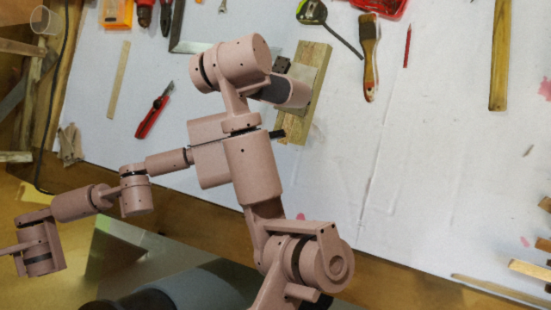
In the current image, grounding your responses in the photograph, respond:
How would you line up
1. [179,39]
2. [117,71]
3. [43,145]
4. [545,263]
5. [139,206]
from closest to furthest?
[545,263] → [139,206] → [179,39] → [117,71] → [43,145]

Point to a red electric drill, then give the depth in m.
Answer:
(144, 8), 1.105 m

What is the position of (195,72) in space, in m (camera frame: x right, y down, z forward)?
(-0.110, -0.112, 0.609)

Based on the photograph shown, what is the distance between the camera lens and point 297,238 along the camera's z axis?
0.575 metres

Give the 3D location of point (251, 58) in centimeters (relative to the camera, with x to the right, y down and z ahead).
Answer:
(-3.0, -12.3, 57.2)

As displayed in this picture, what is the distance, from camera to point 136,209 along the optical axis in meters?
0.909

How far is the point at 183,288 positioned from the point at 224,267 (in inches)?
8.19

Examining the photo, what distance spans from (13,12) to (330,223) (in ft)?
3.703

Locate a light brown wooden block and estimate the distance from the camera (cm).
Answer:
[320,52], 92.5 cm

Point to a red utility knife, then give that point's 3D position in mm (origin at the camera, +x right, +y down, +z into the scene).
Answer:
[156, 113], at (-299, -105, 1120)

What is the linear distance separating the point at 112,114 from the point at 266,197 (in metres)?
0.745

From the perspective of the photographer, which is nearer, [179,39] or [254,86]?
[254,86]

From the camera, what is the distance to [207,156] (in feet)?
3.023

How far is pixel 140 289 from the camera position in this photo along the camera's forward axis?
1063 mm

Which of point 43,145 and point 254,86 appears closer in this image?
point 254,86

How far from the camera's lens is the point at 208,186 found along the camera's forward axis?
925 mm

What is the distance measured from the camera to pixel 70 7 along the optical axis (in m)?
1.245

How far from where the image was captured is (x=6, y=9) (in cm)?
119.5

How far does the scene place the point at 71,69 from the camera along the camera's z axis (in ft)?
4.131

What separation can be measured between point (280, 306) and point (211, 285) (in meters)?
0.634
